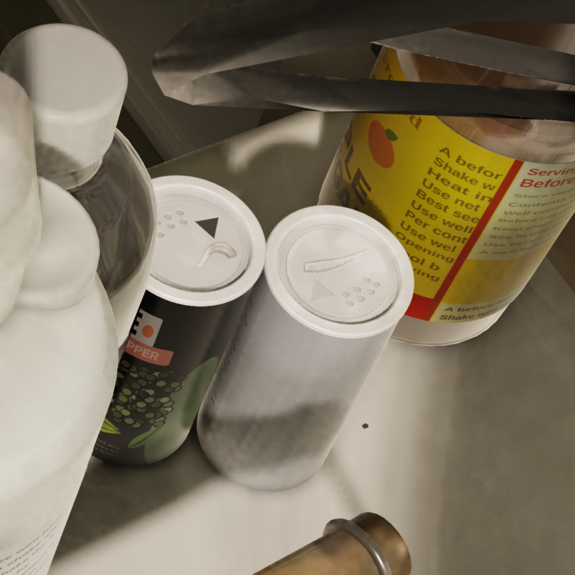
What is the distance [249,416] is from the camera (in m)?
0.575

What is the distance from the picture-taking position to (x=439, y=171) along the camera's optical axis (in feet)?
1.872

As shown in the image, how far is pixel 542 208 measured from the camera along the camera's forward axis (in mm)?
580

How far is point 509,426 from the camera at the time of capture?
0.638 meters

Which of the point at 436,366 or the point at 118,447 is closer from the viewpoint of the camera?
the point at 118,447

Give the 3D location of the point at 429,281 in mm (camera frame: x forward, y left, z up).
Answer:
(609, -42, 2)

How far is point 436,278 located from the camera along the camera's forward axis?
60.8cm

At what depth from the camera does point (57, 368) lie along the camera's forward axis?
14.63 inches

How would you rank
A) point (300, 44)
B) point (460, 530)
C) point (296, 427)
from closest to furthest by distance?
point (300, 44) < point (296, 427) < point (460, 530)

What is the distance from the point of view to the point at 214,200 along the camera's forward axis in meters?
0.547

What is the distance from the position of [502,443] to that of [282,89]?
384 mm

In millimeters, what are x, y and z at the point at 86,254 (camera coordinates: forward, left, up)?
(382, 37, 6)

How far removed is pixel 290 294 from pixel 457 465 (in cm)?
11.3

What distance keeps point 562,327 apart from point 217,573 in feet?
0.498

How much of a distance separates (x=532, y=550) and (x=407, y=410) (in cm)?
5.7

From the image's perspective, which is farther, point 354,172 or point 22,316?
point 354,172

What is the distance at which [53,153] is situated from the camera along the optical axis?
43.3 cm
